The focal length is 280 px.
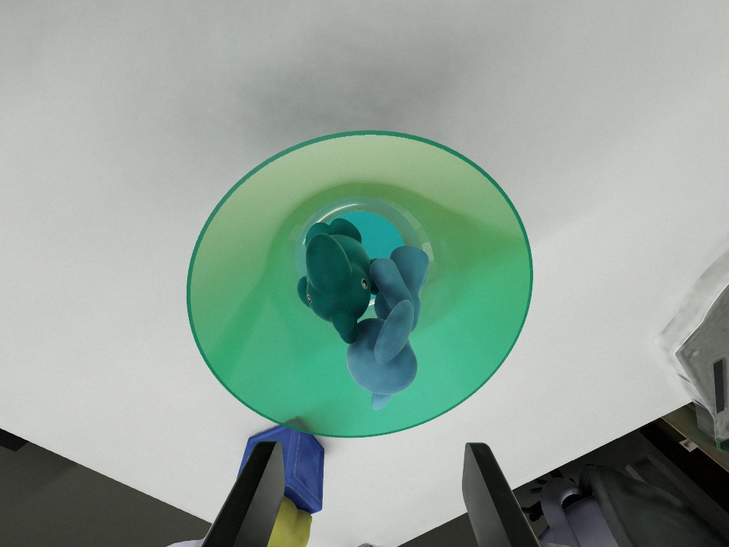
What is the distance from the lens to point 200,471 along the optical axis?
273 millimetres

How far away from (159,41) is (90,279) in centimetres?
14.9

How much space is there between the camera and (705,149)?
0.193 metres

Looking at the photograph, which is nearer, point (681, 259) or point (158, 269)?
point (158, 269)

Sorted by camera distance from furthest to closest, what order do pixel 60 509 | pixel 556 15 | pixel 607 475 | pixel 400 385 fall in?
pixel 60 509 → pixel 607 475 → pixel 556 15 → pixel 400 385

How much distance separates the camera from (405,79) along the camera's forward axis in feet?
0.524

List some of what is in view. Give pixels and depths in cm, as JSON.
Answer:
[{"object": "teal toy animal", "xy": [343, 287], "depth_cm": 13.0}, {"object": "blue toy", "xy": [382, 372], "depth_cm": 12.8}]

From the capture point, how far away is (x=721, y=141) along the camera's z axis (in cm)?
19.1

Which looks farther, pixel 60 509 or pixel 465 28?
pixel 60 509

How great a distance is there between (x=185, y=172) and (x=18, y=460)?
1.639m

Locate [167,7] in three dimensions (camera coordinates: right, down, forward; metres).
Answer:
(-0.094, -0.127, 0.140)

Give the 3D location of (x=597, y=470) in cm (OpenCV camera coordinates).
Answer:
(73.1, 62.2, 82.3)

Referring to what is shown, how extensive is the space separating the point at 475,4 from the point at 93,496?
6.204ft

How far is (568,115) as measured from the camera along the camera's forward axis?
0.575 feet

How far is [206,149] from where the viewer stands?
0.539 ft

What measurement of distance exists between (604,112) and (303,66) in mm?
190

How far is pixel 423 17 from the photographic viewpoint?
149 mm

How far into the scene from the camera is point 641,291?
23.8 cm
